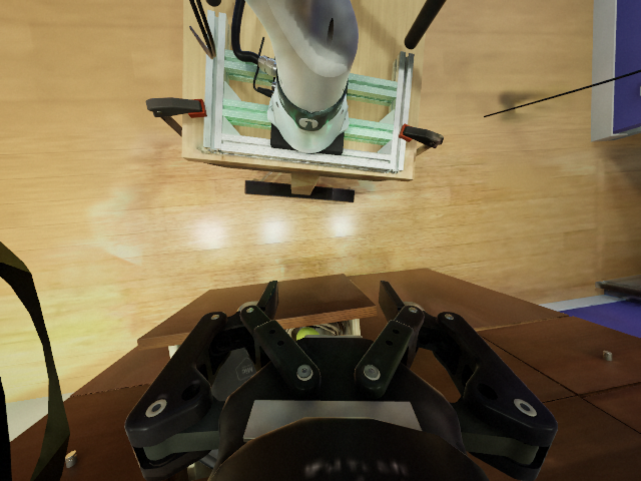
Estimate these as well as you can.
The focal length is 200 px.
<question>The spot at pixel column 80, row 285 and the spot at pixel column 173, row 451: which of them is farther from the lens? Reply in plain English.</question>
<answer>The spot at pixel column 80, row 285 is further away.</answer>
<question>the depth at the spot at pixel column 70, row 359 (mm)? Reply in plain English.</question>
<answer>I'd say 1134 mm.</answer>
<question>Am I right that the spot at pixel column 426, row 85 is closer to the camera than the spot at pixel column 169, row 70, or not? Reply YES or NO.</question>
<answer>NO</answer>
<question>What's the distance from my viewpoint to the spot at pixel column 63, row 21 (mm)? Reply in plain English.</question>
<answer>Somewhere near 1016 mm.</answer>
<question>How distant is the spot at pixel column 63, row 21 from the spot at pixel column 169, row 70 (mm)? Reply in plain English.</question>
<answer>Roughly 537 mm.</answer>
